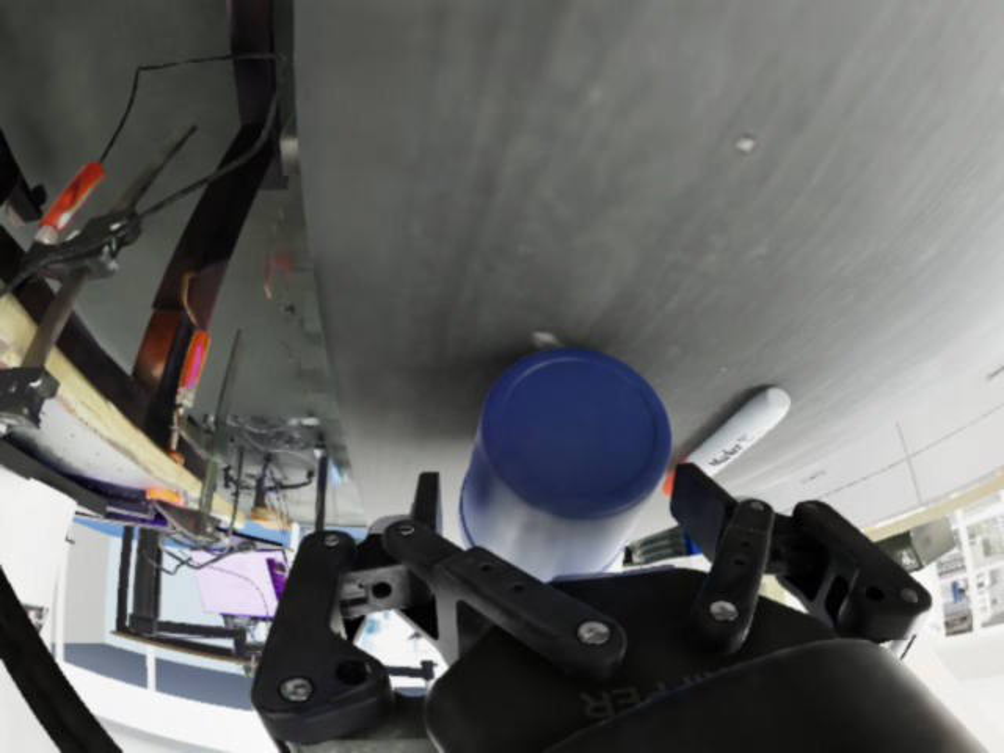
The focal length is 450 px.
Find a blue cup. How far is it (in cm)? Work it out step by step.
Pixel: (538, 455)
Opposite edges: (478, 425), (649, 500)
Size in the image = √((649 - 478)² + (500 - 425)²) = 187 px
Real size ≈ 5.0 cm
Depth = focal length · real size / size in the image = 450 · 5.0 / 187 = 12.0 cm
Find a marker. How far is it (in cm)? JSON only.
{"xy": [717, 457], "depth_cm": 22.0}
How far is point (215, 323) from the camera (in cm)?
130.7
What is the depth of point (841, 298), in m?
0.123
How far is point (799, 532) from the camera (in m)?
0.108
